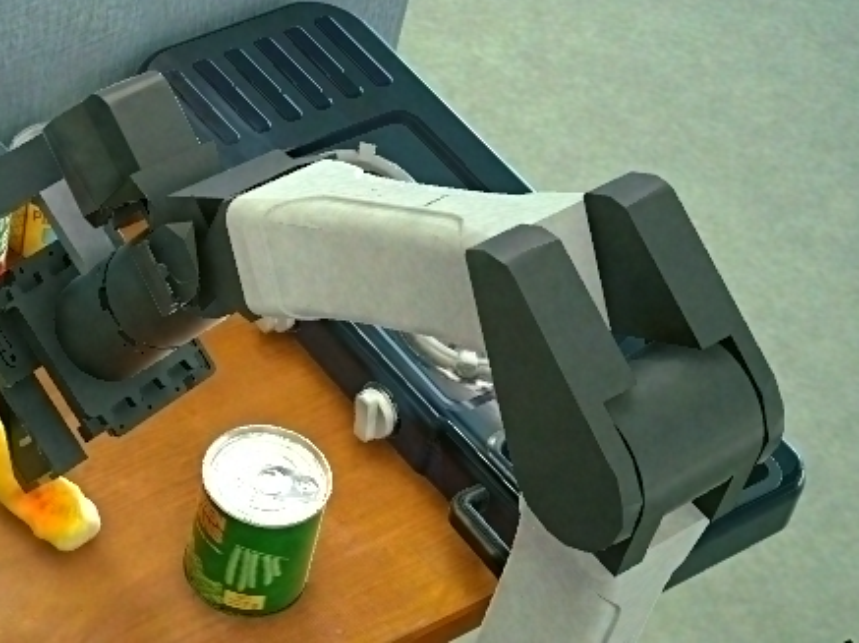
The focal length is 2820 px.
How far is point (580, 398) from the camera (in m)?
1.059
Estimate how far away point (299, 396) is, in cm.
162.8
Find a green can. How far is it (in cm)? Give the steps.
Position in the image: (258, 520)
Edges: (238, 617), (277, 426)
Size in the image = √((277 - 238)² + (617 - 426)²) = 195 px
Real size ≈ 10.4 cm
Depth = focal length · real size / size in the image = 2820 · 10.4 / 195 = 150.4 cm
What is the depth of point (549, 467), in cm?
108.7
